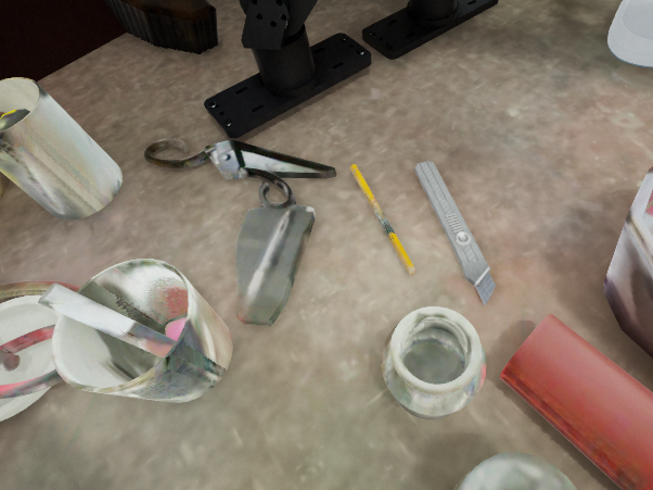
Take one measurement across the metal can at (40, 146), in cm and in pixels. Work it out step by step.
Physical span: about 7.5 cm
Endpoints: (9, 178), (70, 117)
Span in pixels = sqrt((70 - 9)^2 + (178 - 117)^2) = 86 px
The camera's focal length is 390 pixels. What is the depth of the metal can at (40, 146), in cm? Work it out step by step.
Depth = focal length * physical span / span in pixels = 390 * 7.5 / 86 = 34.0 cm
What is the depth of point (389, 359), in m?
0.246
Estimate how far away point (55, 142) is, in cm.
34.8
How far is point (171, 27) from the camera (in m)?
0.498
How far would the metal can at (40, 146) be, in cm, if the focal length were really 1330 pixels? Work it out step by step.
Depth = focal length * physical span / span in pixels = 1330 * 7.5 / 86 = 116.0 cm
